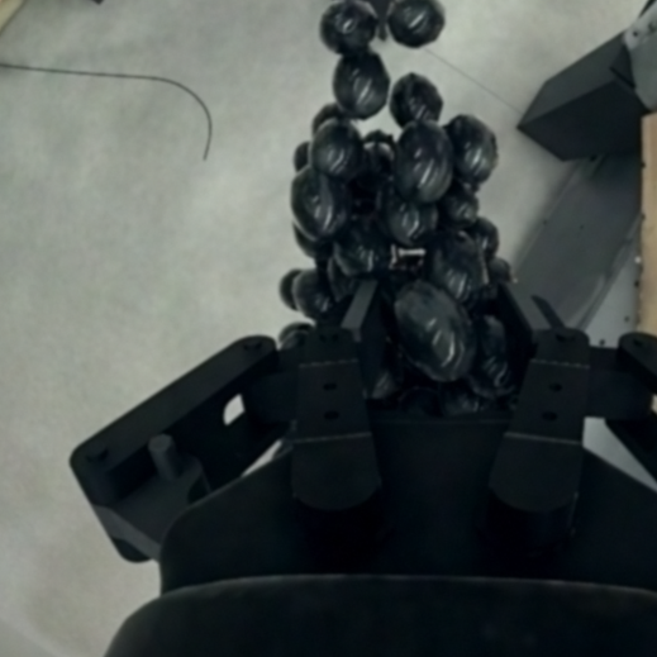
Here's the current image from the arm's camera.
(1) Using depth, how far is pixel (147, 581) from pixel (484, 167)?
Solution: 1640 mm.
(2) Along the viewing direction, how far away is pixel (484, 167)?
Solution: 138 mm.
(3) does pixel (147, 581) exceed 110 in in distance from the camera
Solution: No.
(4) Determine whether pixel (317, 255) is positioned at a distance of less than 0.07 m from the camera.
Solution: No.
